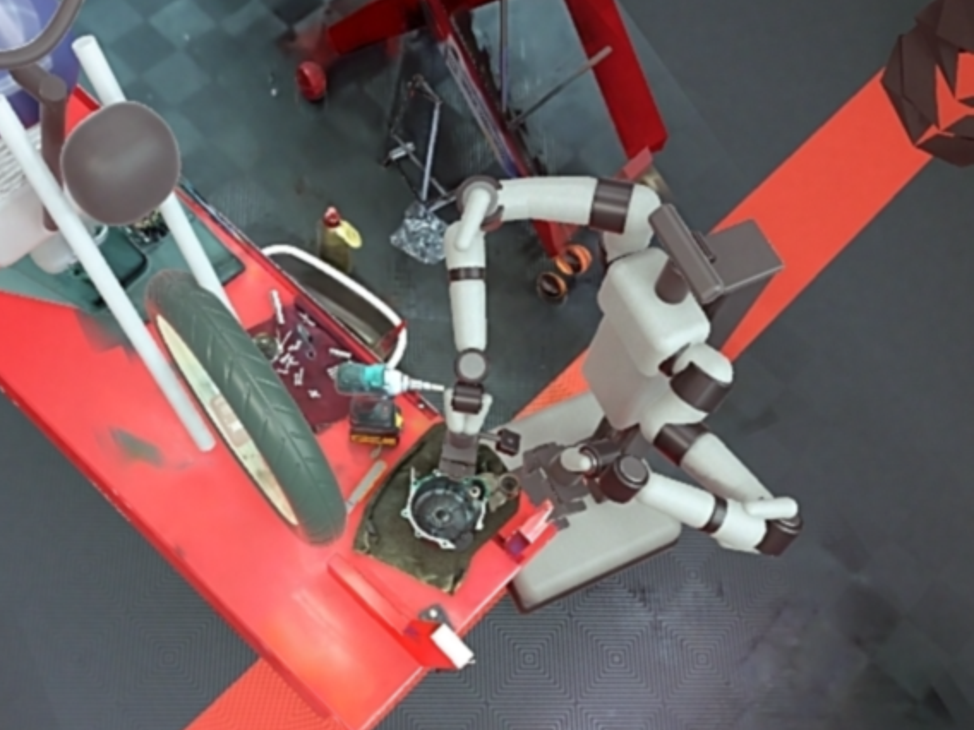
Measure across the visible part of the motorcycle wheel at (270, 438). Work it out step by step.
Actual size ~ 54.7 cm
Opposite edges: (159, 272), (338, 541)
Size in the image = sqrt((338 - 159)**2 + (541 - 272)**2) = 323 px
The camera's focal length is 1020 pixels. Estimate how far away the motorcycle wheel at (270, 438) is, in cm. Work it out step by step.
Depth = focal length * actual size / size in the image = 1020 * 54.7 / 323 = 172.7 cm
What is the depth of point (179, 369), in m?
2.040
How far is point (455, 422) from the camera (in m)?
1.855
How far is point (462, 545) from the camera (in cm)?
209.7
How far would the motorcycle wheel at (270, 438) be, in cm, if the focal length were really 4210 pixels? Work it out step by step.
Depth = focal length * actual size / size in the image = 4210 * 54.7 / 323 = 713.0 cm
